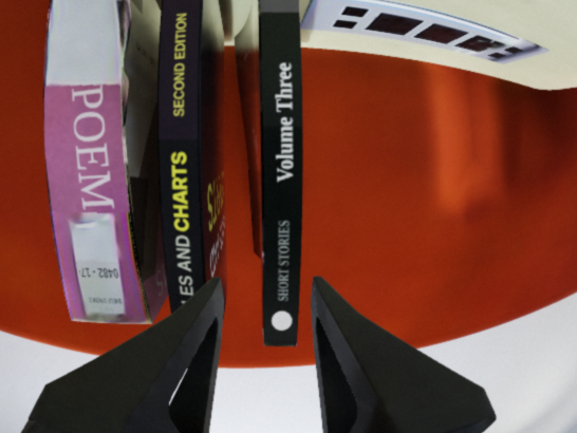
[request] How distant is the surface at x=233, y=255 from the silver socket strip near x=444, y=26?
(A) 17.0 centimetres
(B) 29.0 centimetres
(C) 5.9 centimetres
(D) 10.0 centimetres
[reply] (B)
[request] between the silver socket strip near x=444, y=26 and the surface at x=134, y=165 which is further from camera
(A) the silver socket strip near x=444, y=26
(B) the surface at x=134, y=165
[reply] (A)
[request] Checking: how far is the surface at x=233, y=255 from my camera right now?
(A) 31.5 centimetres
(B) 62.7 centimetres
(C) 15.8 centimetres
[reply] (A)
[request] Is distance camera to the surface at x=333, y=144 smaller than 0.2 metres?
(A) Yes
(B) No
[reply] (B)
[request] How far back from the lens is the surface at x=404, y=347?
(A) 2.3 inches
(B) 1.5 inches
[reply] (A)
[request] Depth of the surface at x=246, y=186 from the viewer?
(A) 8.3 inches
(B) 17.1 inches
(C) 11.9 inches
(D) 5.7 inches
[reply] (C)
